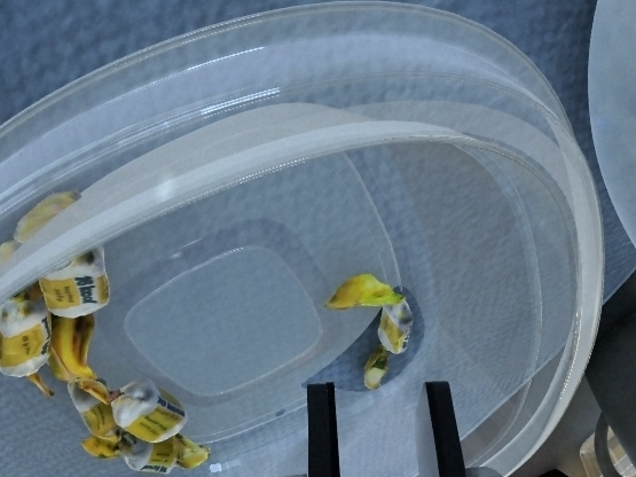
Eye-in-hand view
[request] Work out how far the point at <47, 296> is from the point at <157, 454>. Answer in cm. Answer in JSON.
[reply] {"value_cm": 7.7}
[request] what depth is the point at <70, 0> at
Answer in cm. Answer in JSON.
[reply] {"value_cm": 7.1}
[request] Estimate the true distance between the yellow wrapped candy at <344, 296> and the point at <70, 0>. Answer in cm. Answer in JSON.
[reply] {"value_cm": 10.9}
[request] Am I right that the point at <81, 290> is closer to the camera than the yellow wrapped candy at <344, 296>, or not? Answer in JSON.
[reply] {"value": true}
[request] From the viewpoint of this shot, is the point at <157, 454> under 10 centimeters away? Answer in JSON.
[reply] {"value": false}
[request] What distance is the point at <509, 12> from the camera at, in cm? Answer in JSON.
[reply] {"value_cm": 10.1}
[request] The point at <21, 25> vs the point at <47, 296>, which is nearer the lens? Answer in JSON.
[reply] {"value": "point at <21, 25>"}
